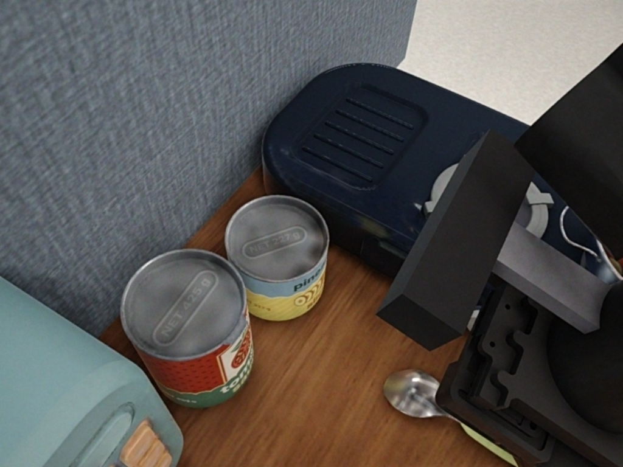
- depth reading for the tomato sauce can at (171, 298) (millimeters): 302
- camera depth of the surface at (371, 150) (millimeters): 415
- camera depth of the surface at (336, 22) (millimeters): 472
- larger camera distance the surface at (391, 231) or the surface at (613, 348): surface at (391, 231)
- farther one between the surface at (386, 27) and the surface at (49, 367): surface at (386, 27)
- camera range to the surface at (44, 247) (millimeters): 295
